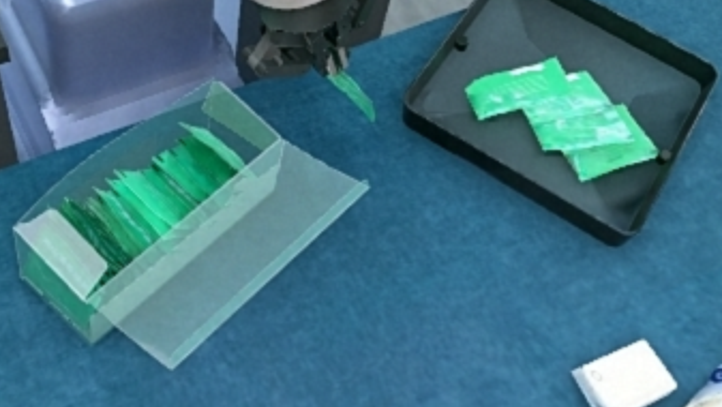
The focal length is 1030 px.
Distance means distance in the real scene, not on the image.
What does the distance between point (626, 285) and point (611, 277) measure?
0.016 m

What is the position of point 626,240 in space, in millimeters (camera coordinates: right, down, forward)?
(264, 37, 1045)

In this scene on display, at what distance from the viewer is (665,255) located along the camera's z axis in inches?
41.96

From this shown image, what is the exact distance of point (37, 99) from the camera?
48.33 inches

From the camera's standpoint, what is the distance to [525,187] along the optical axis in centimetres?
106.0

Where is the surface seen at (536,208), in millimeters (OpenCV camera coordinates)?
(179, 5, 1071)

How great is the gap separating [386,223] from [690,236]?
31.7 cm

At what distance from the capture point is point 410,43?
3.805 feet

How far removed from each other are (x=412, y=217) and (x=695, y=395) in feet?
1.026

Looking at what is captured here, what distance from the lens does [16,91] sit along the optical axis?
4.491 feet

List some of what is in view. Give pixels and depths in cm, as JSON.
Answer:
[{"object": "green sachet", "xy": [583, 161], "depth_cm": 109.7}, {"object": "clear box", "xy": [268, 198], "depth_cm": 90.6}, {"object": "small white tissue pack", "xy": [607, 395], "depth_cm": 95.1}, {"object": "black tray", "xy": [654, 71], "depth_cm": 118.6}]

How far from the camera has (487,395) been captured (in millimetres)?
956

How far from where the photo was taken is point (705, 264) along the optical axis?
3.505 feet

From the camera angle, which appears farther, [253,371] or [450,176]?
[450,176]

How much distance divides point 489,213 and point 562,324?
134 millimetres

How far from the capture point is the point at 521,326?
998 mm
